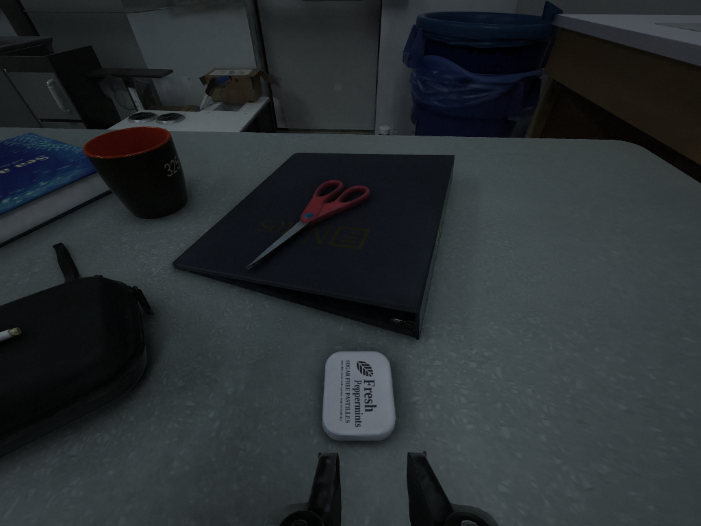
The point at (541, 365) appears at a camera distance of twenty-four centimetres.
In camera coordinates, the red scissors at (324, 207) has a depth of thirty-four centimetres.
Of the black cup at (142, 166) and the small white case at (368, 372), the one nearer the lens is the small white case.
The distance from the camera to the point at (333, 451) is nineteen centimetres.
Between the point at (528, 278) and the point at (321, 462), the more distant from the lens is the point at (528, 278).
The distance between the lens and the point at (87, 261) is thirty-two centimetres.
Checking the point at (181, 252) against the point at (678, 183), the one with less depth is the point at (181, 252).
